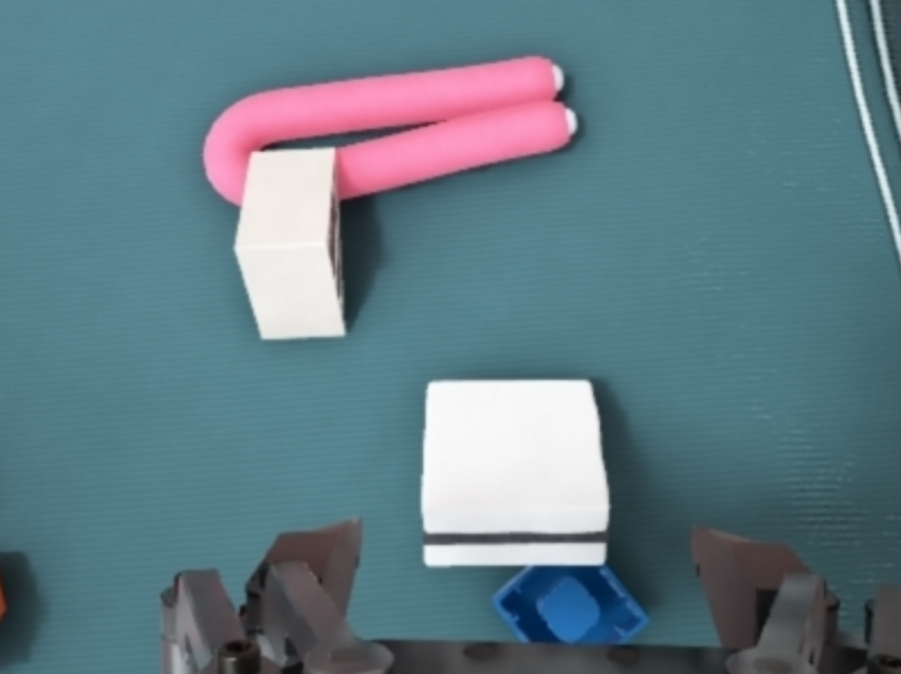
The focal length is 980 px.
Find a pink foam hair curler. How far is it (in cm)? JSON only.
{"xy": [508, 105], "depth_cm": 33.0}
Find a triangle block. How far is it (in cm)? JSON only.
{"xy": [284, 279], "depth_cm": 30.0}
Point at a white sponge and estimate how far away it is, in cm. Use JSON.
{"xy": [503, 451], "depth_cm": 27.5}
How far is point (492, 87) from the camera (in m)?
0.33
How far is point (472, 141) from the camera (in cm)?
32.2
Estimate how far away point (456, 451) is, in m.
0.28
